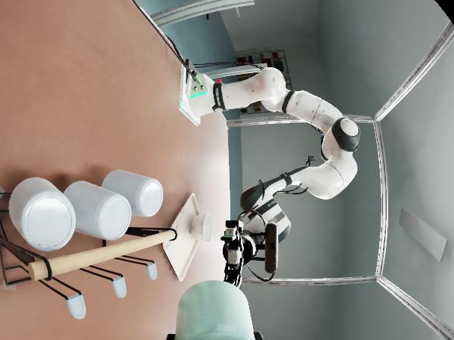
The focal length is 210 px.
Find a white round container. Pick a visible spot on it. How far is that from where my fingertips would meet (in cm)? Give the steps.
Where the fingertips would meet: pixel (213, 339), depth ≈ 14.0 cm
White round container: pixel (204, 235), depth ≈ 87.5 cm
Ahead = object depth − fingertip depth = 87.5 − 14.0 = 73.5 cm
Right of the fingertips ≈ -1.9 cm
Down from the fingertips ≈ 5.4 cm
Total distance = √(ahead² + right² + down²) = √(73.5² + (-1.9)² + 5.4²) = 73.7 cm
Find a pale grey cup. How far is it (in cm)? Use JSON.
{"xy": [46, 226], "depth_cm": 14.4}
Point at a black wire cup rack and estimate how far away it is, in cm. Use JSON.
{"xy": [63, 265], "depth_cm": 13.7}
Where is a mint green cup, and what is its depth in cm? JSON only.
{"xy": [224, 323], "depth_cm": 12.0}
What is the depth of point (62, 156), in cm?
30.0
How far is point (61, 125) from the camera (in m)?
0.292
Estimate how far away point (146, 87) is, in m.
0.537
